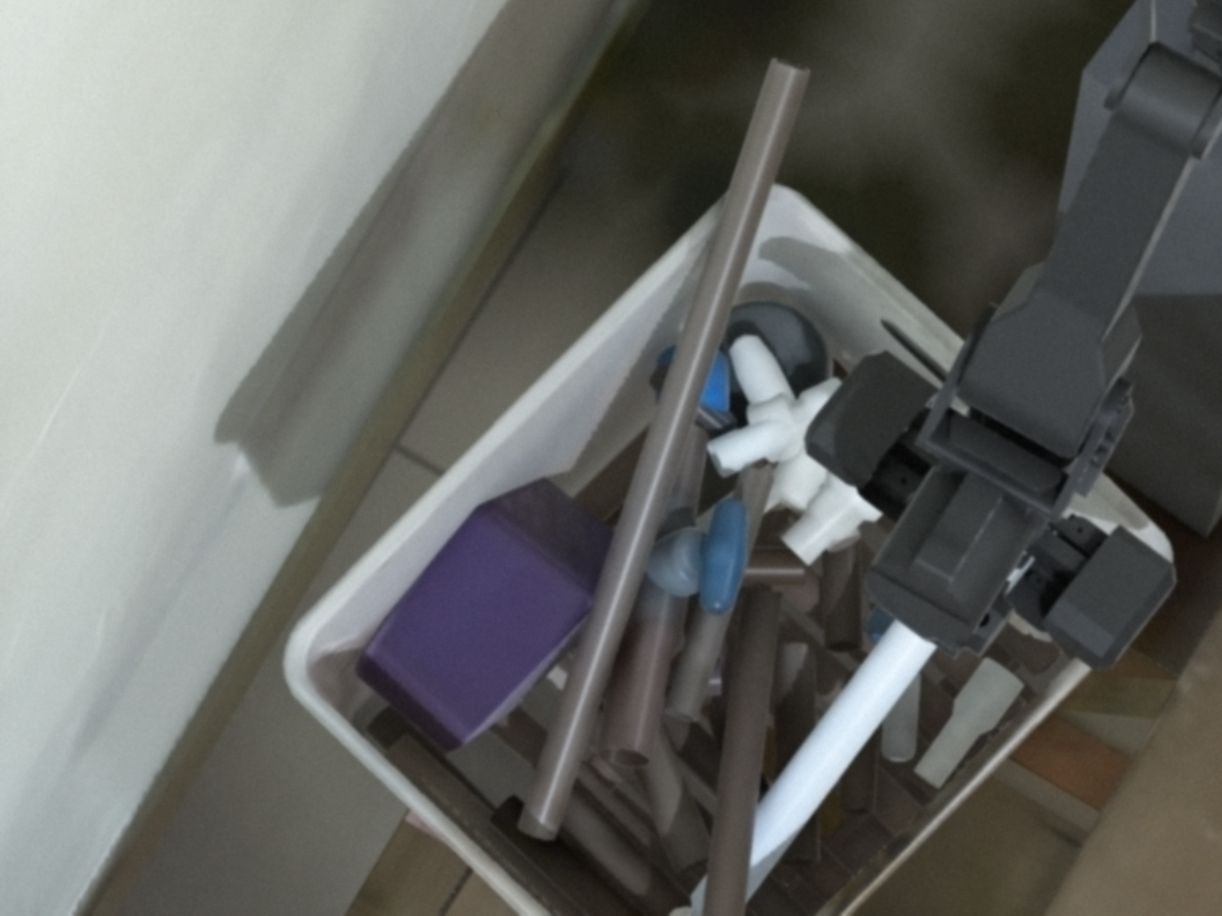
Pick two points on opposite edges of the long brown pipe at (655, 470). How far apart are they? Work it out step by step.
Actual span: about 41.6 cm
Edges: (534, 835), (792, 63)
Apparent span = sqrt((792 - 534)^2 + (835 - 63)^2) = 814 px
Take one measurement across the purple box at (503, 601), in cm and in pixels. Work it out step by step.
Actual span: about 14.4 cm
Edges: (407, 718), (583, 507)
Apparent span = sqrt((583 - 407)^2 + (718 - 507)^2) = 275 px
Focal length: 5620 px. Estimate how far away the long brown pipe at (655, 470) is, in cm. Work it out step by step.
Depth = focal length * actual span / apparent span = 5620 * 41.6 / 814 = 287.2 cm
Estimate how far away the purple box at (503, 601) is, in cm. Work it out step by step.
Depth = focal length * actual span / apparent span = 5620 * 14.4 / 275 = 294.3 cm
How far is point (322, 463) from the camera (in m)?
3.35
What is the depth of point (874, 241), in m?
3.52
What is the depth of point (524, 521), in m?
2.88
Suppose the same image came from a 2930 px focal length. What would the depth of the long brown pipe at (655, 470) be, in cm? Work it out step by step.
Depth = focal length * actual span / apparent span = 2930 * 41.6 / 814 = 149.7 cm
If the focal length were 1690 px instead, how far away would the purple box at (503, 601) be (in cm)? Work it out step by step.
Depth = focal length * actual span / apparent span = 1690 * 14.4 / 275 = 88.5 cm
